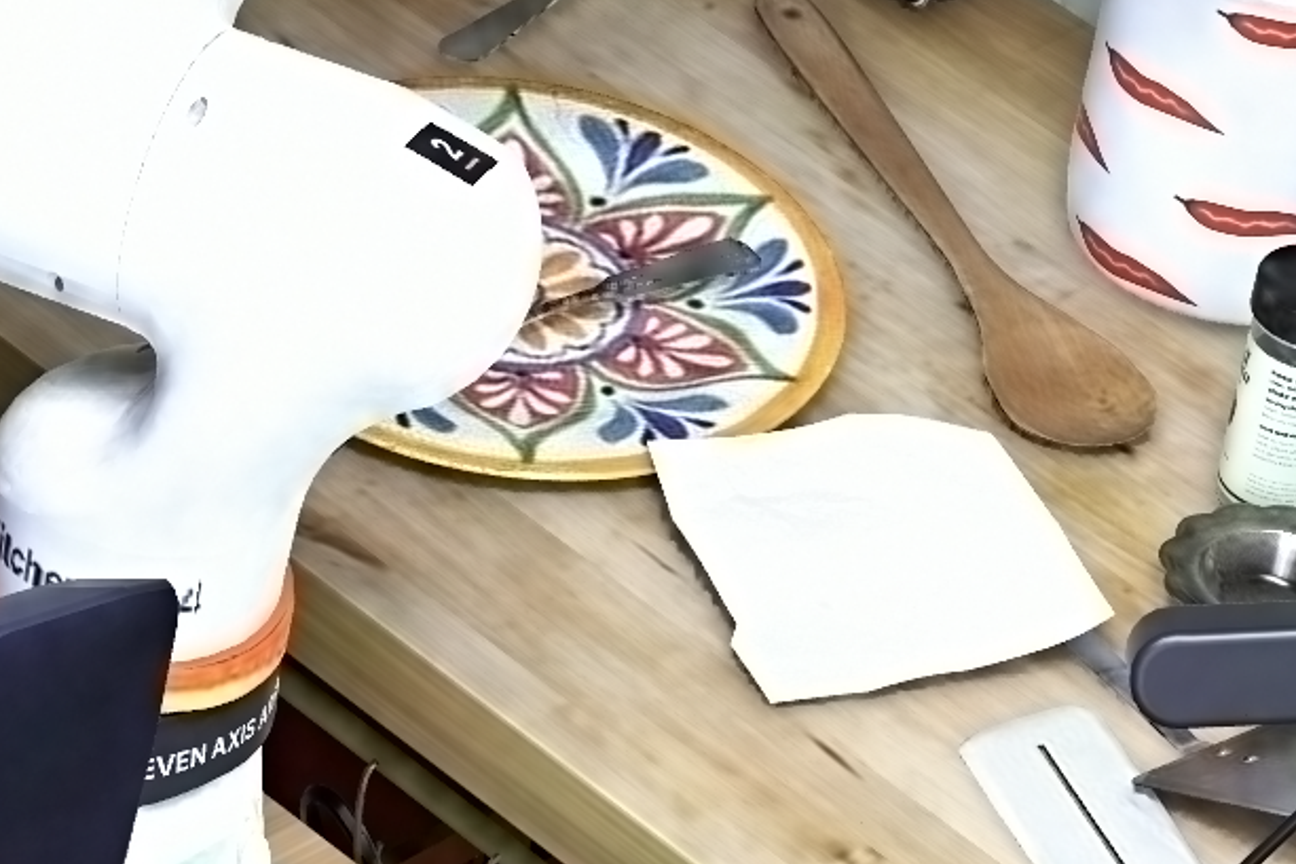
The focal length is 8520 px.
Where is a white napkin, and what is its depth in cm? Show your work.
Pixel: (787, 543)
Endpoints: (708, 573), (1058, 524)
Size in the image = √((1058 − 708)² + (573 − 524)²) = 353 px
Physical size ≈ 14.2 cm
Depth = focal length × physical size / size in the image = 8520 × 14.2 / 353 = 342.7 cm
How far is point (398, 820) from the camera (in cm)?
390.4
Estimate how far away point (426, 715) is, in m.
3.27
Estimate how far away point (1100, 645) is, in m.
3.32
